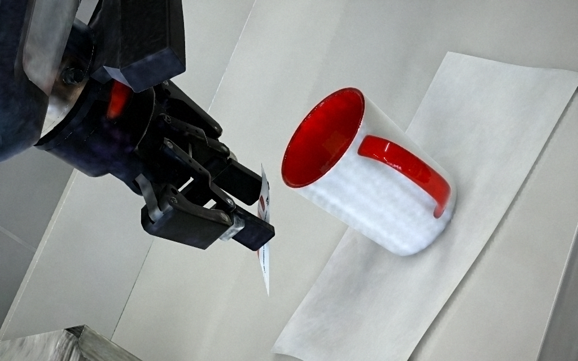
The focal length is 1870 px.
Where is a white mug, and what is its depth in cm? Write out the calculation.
Pixel: (385, 199)
Edges: (300, 123), (448, 221)
Size in pixels = √((448 − 300)² + (221 − 123)²) = 178 px
Physical size ≈ 13.6 cm
Depth = focal length × physical size / size in pixels = 1870 × 13.6 / 178 = 142.9 cm
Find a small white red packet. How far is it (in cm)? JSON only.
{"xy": [263, 194], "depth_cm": 127.6}
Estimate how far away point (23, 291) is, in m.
1.70
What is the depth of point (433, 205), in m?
1.40
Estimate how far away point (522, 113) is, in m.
1.42
